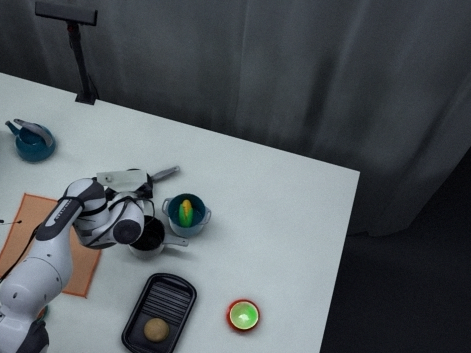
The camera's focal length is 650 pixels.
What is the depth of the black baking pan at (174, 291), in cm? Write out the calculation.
Physical span ~ 15.5 cm
Edges: (135, 305), (183, 327)
Span in pixels = sqrt((183 - 135)**2 + (327 - 305)**2) = 53 px
Depth = focal length * physical span / span in pixels = 650 * 15.5 / 53 = 190.1 cm
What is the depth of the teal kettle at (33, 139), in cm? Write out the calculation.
Physical span ~ 14.0 cm
Edges: (26, 121), (42, 161)
Span in pixels = sqrt((42 - 26)**2 + (161 - 121)**2) = 43 px
Depth = focal length * physical span / span in pixels = 650 * 14.0 / 43 = 211.6 cm
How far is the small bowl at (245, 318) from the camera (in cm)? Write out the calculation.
Physical span ~ 7.9 cm
Edges: (244, 301), (244, 329)
Span in pixels = 329 - 301 = 28 px
Depth = focal length * physical span / span in pixels = 650 * 7.9 / 28 = 183.4 cm
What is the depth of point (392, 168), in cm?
232.5
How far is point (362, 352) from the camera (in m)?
2.73
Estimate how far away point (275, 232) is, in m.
2.04
